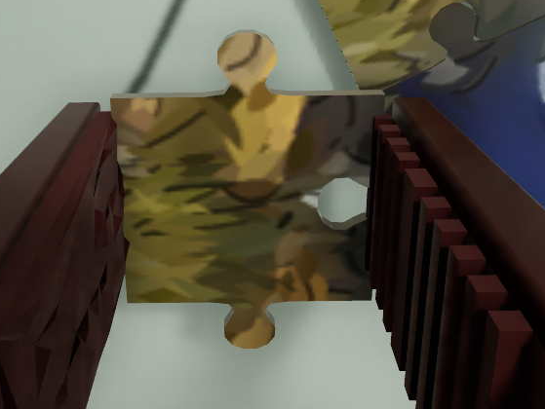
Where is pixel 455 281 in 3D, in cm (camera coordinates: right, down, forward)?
(1.3, 0.5, 5.0)

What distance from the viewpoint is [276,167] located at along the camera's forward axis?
7.9 cm

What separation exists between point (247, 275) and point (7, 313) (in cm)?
4.6

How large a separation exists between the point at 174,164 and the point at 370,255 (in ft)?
0.085

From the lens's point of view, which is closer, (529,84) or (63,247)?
(63,247)

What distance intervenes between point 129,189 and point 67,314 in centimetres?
2.6

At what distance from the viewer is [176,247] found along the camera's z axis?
8.3 centimetres

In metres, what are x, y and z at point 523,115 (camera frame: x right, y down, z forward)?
(0.037, -0.013, 0.099)

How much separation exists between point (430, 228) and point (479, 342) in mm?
13

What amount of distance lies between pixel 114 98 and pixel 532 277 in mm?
48

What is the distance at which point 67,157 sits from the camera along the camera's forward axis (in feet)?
0.207

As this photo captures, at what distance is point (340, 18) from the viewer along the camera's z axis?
9.1cm

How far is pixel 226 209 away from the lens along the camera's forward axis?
0.081m

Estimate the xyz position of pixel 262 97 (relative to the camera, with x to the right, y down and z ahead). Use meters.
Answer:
(-0.001, -0.012, 0.075)

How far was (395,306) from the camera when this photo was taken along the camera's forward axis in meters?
0.069

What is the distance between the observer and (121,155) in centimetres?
7.7

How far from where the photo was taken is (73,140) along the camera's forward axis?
0.217ft

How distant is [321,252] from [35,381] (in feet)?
0.146

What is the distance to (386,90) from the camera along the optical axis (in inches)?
3.78

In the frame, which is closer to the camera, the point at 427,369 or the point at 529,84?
the point at 427,369
